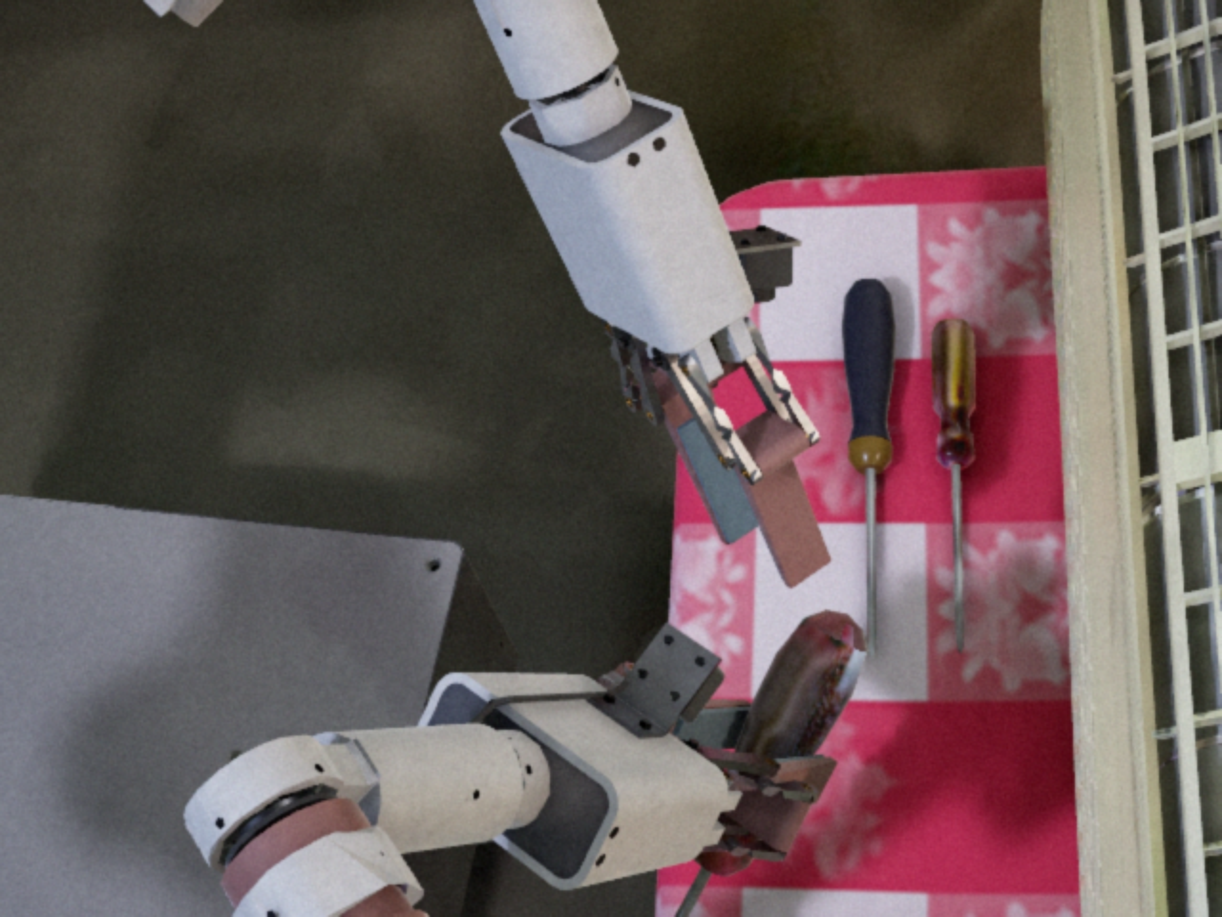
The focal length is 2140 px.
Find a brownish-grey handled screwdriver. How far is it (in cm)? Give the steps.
Location: (781, 723)
Edges: (767, 671), (843, 709)
Size in pixels = √((843 − 767)² + (709 − 671)²) = 85 px
Physical size ≈ 3.5 cm
Depth = focal length × physical size / size in pixels = 2140 × 3.5 / 85 = 88.1 cm
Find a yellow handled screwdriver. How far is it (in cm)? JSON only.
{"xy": [948, 333], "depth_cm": 113.4}
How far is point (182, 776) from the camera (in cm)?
151.6
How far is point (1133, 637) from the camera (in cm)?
80.3
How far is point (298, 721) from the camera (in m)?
1.52
